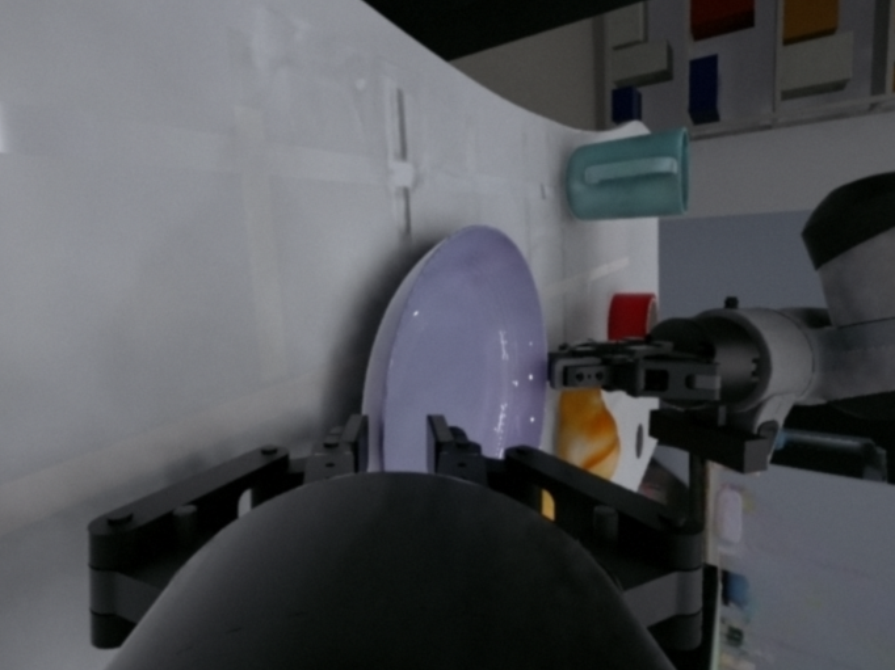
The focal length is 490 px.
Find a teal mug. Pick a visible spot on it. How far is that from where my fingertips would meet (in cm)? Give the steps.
Where the fingertips would meet: at (397, 444), depth ≈ 19.2 cm
Teal mug: at (642, 182), depth ≈ 42.5 cm
Ahead = object depth - fingertip depth = 42.5 - 19.2 = 23.3 cm
Right of the fingertips ≈ 21.2 cm
Down from the fingertips ≈ -16.1 cm
Distance = √(ahead² + right² + down²) = √(23.3² + 21.2² + (-16.1)²) = 35.4 cm
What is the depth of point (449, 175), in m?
0.296
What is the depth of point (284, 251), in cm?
19.3
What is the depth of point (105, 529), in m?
0.102
